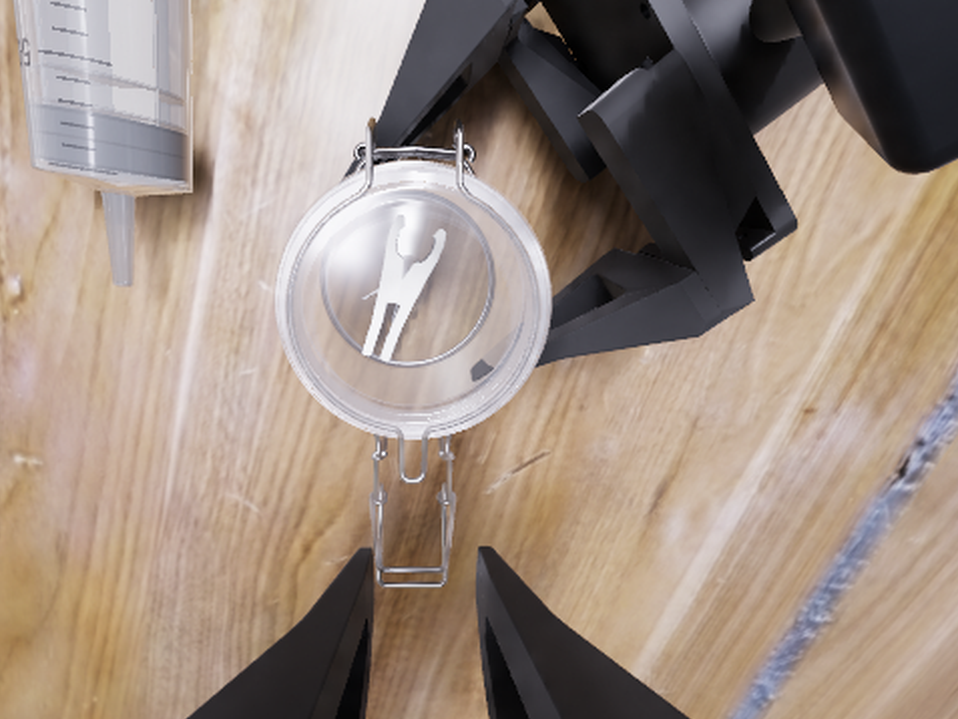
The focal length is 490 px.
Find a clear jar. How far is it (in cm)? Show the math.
Pixel: (366, 288)
Edge pixels: (308, 391), (551, 293)
Size in the image = sqrt((551 - 308)**2 + (391 - 293)**2) = 262 px
True size ~ 7.3 cm
Distance = focal length * true size / size in the image = 490 * 7.3 / 262 = 13.7 cm
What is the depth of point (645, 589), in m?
0.275
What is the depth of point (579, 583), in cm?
27.2
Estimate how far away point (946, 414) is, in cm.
24.4
